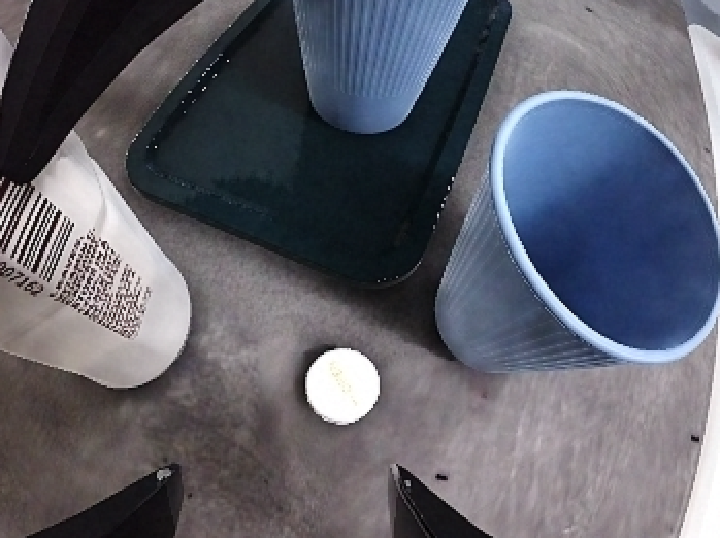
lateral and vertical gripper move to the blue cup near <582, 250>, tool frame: Right by 11.6 centimetres / up by 5.7 centimetres
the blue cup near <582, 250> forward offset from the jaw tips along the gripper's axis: 6.8 centimetres
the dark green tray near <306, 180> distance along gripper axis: 12.1 centimetres
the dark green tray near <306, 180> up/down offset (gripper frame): Up by 8.3 centimetres
